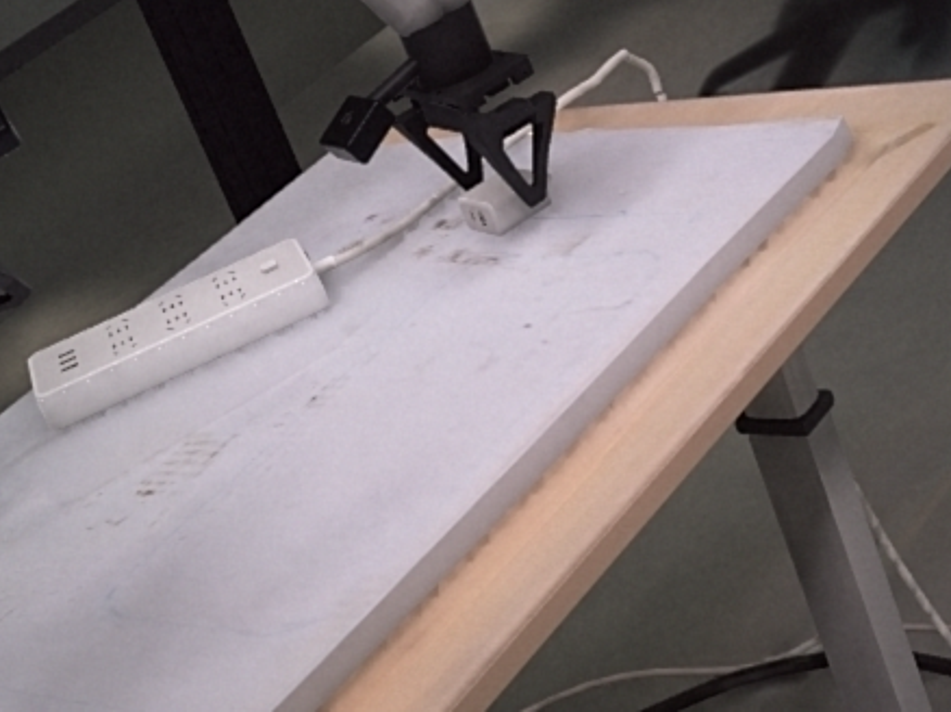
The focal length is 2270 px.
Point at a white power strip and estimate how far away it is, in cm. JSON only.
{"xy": [146, 344], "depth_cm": 158.7}
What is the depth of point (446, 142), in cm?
182.3
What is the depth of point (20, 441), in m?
1.592
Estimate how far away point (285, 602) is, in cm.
125.7
